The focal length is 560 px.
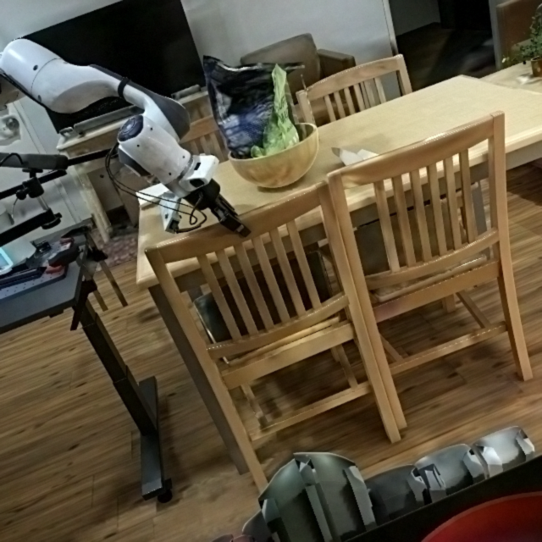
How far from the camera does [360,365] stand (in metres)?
2.09

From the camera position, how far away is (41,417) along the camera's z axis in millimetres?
2436

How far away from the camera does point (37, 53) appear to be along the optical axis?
119.6 cm

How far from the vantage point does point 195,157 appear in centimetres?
118.3

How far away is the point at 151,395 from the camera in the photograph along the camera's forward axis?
7.099ft

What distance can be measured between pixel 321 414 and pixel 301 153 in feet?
2.96

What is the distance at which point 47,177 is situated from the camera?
2.05 meters

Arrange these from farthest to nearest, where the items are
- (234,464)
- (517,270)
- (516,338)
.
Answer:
(517,270), (234,464), (516,338)

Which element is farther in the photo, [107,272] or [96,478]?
[96,478]

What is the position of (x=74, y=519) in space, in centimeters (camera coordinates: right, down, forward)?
(-65.5, 82.6, 186.5)

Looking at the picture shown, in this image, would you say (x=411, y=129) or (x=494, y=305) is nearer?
(x=411, y=129)

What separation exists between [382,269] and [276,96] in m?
0.61

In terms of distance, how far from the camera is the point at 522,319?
203.5 cm

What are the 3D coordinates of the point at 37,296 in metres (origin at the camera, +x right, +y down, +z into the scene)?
(-0.615, 0.068, 1.480)

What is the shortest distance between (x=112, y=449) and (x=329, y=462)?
1.75 metres

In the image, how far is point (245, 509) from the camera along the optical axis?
1690 millimetres

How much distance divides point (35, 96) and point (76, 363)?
179.0 centimetres
